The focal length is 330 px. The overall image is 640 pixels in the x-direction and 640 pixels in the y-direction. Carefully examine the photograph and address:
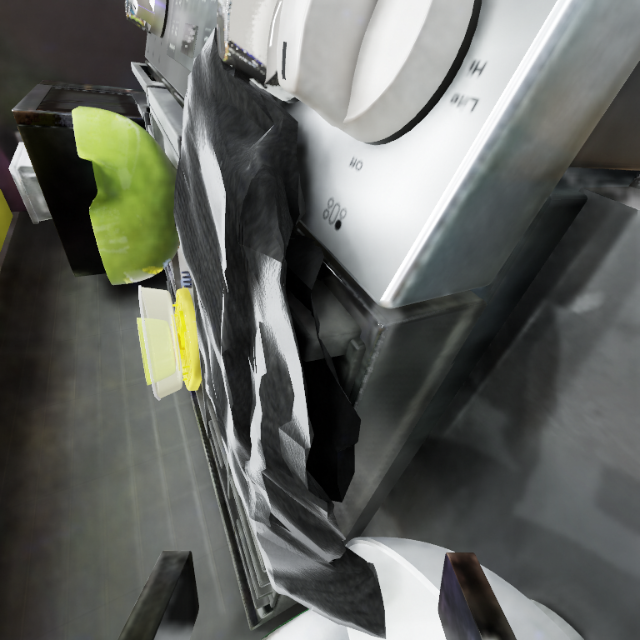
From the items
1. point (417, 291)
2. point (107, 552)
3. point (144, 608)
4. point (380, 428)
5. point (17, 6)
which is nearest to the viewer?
point (144, 608)

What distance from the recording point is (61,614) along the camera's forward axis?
0.447 m

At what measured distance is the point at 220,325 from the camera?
189mm

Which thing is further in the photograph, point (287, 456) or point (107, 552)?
point (107, 552)

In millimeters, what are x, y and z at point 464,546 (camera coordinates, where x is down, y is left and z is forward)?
(145, -93, 210)

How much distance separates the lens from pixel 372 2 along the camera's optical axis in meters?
0.082

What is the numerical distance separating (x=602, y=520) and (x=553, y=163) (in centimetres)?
14.2

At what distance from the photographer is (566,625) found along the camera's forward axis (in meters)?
0.156

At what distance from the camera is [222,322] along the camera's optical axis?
16.7 centimetres

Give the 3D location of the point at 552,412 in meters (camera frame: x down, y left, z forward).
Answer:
(0.041, -0.102, 0.144)

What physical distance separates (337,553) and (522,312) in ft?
0.447

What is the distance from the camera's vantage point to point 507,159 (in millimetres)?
86

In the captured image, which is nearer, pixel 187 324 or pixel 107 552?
pixel 187 324

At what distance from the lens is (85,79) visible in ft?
3.510

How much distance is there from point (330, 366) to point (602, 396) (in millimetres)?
106

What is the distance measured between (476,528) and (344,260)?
0.615 feet

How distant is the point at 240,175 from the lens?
4.85 inches
